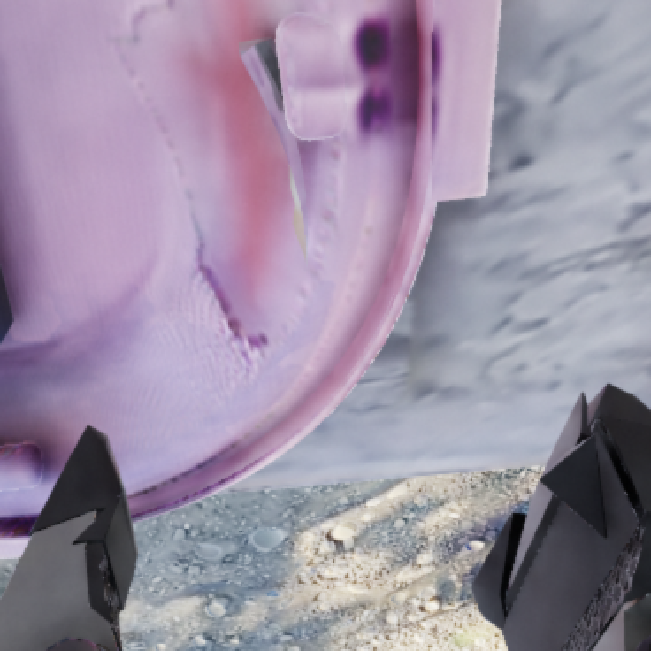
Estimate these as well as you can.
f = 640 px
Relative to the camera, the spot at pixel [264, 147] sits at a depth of 17.3 cm.
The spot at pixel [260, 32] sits 15.5 cm from the camera.
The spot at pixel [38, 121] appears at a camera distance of 17.6 cm.
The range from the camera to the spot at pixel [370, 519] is 151.0 cm.
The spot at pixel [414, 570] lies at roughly 164.1 cm from the camera.
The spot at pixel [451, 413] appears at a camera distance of 25.6 cm.
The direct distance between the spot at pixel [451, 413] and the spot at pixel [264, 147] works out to 13.3 cm.
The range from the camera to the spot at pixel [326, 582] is 166.3 cm.
